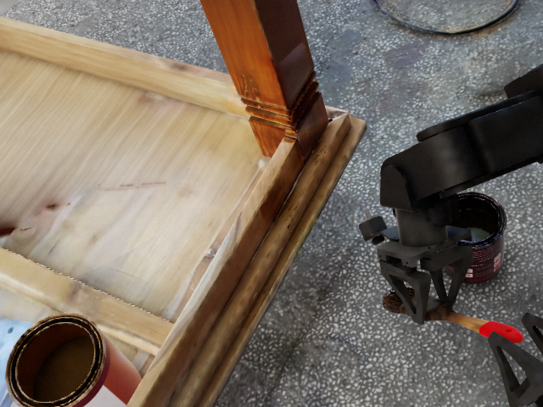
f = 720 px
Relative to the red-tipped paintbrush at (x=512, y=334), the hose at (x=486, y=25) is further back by 77 centimetres.
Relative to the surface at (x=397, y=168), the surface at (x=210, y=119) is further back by 24 centimetres.
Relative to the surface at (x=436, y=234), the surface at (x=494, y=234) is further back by 31 centimetres.
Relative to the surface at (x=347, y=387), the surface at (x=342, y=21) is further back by 49 centimetres.
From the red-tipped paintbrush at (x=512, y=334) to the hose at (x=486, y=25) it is 95 centimetres.
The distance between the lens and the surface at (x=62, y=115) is 112 centimetres.
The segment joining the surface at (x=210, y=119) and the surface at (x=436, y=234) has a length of 39 centimetres.
